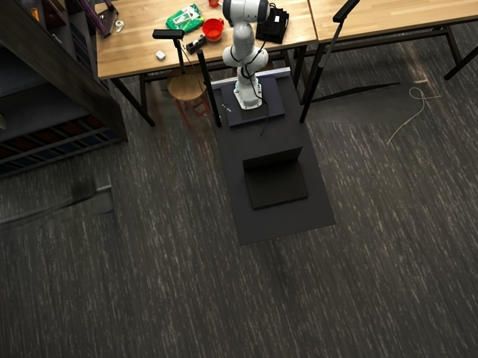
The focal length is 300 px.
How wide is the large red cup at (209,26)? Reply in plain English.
My estimate is 0.14 metres.

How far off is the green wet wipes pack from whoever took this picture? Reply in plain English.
It's 2.07 metres away.

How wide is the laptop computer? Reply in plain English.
I'd estimate 0.35 metres.

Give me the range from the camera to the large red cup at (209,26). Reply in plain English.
Around 2.06 metres.

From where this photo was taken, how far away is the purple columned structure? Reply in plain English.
That's 2.13 metres.

